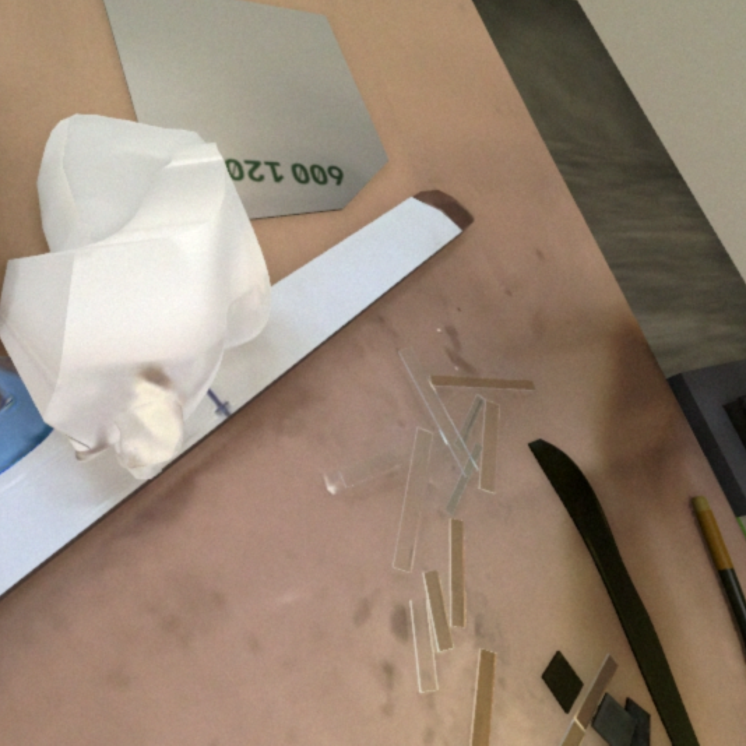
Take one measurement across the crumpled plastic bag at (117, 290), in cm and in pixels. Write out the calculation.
Physical size ≈ 12.2 cm
Edges: (18, 258), (256, 335)
Size in pixels = √((256 - 18)² + (335 - 258)²) = 250 px
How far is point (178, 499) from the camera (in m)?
0.301
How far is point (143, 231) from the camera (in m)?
0.261
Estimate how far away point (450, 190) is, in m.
0.513
